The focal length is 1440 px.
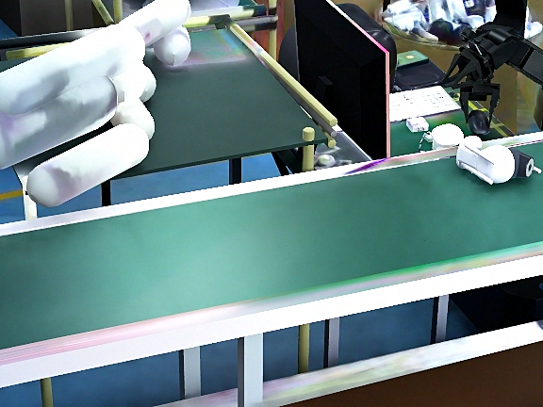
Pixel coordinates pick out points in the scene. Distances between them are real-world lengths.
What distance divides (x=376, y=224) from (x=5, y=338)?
2.871 feet

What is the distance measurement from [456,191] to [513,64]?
19.65 inches

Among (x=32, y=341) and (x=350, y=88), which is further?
(x=350, y=88)

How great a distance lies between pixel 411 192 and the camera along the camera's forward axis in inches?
130.10

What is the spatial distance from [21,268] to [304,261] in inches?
23.38

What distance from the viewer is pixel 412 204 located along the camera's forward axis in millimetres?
3256

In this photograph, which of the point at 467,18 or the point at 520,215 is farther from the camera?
the point at 467,18

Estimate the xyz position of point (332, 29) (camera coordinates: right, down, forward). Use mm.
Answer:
(148, -424, 3509)

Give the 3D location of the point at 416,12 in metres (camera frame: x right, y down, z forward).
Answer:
(0.527, -0.695, 5.241)

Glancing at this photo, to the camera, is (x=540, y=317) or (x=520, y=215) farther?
(x=540, y=317)

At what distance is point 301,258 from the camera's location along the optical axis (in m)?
3.05

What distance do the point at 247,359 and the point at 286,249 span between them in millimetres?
284

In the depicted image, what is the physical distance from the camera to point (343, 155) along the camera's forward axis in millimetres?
3679

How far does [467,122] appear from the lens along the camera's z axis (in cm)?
379.0

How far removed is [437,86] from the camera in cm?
401.5

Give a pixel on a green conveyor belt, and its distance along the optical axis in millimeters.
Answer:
(190, 258), 3040 millimeters

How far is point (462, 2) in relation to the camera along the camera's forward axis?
209.54 inches

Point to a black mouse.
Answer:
[477, 119]

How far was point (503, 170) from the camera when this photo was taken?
3.29m
